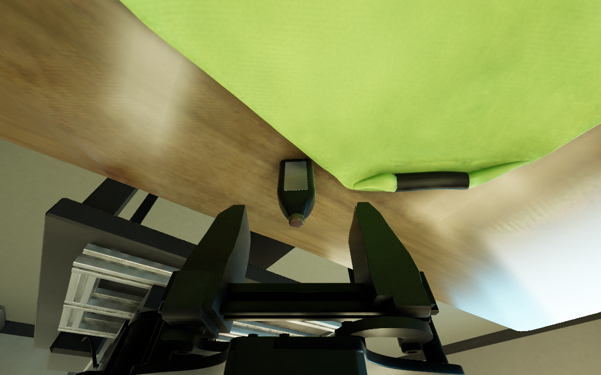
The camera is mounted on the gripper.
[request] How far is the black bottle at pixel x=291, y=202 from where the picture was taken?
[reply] Roughly 11.7cm
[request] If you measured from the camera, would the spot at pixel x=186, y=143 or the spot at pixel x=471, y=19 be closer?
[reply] The spot at pixel x=471, y=19
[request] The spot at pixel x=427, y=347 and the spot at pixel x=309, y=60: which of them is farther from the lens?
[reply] The spot at pixel x=309, y=60
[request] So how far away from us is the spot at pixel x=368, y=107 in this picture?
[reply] Roughly 12.4cm
